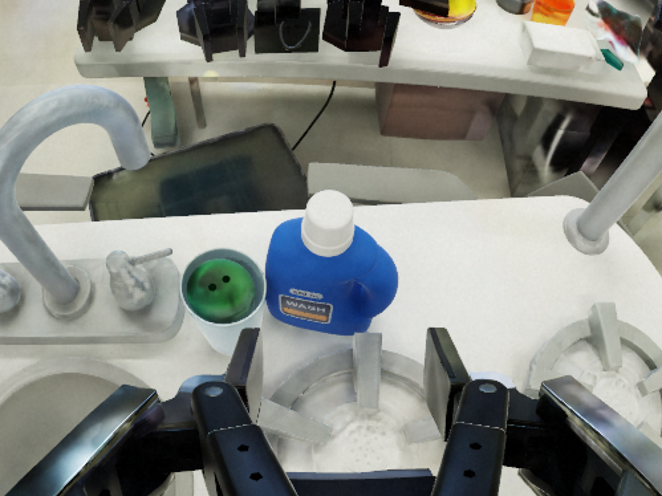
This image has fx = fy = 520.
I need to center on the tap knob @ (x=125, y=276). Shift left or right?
left

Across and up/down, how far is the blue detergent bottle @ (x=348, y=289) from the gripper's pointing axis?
right 7 mm, down 18 mm

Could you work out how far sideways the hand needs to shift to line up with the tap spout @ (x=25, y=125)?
left 141 mm

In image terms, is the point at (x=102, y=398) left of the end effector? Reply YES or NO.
YES

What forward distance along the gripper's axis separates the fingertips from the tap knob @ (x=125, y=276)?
approximately 115 mm

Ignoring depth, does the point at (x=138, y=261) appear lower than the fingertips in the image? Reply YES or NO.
NO

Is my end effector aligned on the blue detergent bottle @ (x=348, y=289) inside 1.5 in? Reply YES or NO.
YES

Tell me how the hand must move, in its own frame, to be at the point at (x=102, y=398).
left 160 mm, down 116 mm, forward 135 mm

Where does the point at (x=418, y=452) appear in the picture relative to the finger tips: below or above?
below

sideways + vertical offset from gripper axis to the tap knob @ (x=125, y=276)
left 121 mm, down 15 mm

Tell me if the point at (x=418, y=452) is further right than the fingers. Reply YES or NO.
YES

